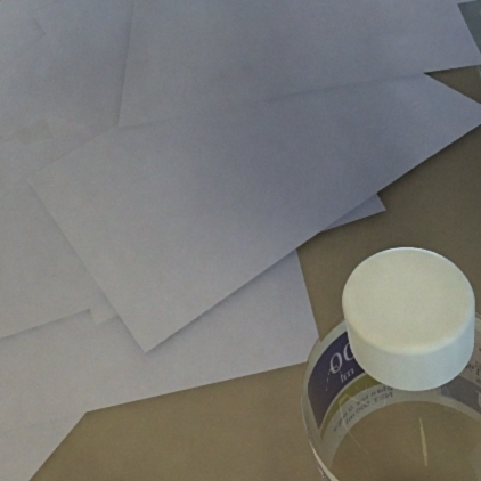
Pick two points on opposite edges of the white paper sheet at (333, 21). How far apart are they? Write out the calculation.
True size: about 29.6 cm
Endpoints: (127, 57), (455, 0)
Size in the image = sqrt((455 - 127)^2 + (57 - 0)^2) = 333 px
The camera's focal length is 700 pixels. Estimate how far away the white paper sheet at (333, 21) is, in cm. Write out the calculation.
Distance from the camera = focal length * true size / size in the image = 700 * 29.6 / 333 = 62.2 cm
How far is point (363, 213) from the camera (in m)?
0.46
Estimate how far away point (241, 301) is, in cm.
43.8
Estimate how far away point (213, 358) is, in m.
0.41
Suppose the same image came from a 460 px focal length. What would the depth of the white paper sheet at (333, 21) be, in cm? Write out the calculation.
Distance from the camera = focal length * true size / size in the image = 460 * 29.6 / 333 = 40.9 cm
